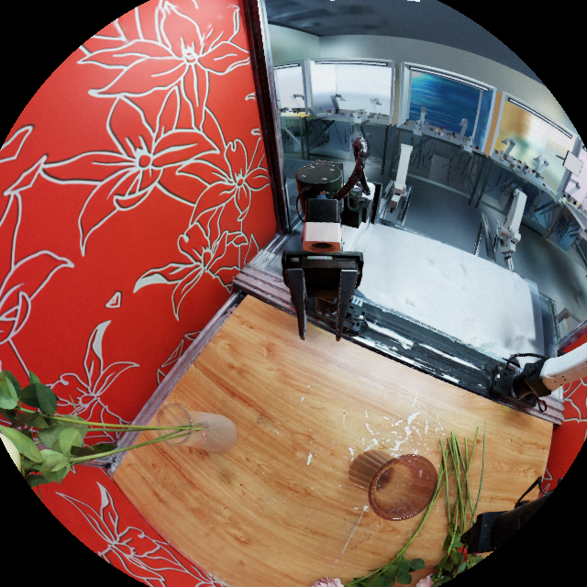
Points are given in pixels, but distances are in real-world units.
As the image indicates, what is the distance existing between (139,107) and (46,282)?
34.4 centimetres

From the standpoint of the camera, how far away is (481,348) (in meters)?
0.473

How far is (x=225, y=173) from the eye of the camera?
0.494 m

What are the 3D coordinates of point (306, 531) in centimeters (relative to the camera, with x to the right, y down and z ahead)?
(2.7, 48.8, 27.5)

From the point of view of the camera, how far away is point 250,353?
1.790 ft

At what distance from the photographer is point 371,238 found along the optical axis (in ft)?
2.510

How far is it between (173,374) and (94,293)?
0.352m

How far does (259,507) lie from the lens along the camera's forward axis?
316 millimetres

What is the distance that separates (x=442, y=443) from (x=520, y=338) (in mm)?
451

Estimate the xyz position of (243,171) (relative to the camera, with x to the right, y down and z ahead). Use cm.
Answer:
(-13.7, -33.4, 54.3)

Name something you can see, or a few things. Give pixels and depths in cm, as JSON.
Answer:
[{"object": "brown ribbed glass vase", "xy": [405, 486], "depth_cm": 22.4}]

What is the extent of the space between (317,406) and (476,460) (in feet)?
1.430

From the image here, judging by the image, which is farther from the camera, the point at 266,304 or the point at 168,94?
the point at 266,304

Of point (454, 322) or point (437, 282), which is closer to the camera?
point (454, 322)

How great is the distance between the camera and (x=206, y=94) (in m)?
0.327

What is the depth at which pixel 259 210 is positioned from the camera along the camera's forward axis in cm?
67.9

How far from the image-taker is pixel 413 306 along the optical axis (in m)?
0.578

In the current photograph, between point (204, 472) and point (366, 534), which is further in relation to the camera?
point (204, 472)
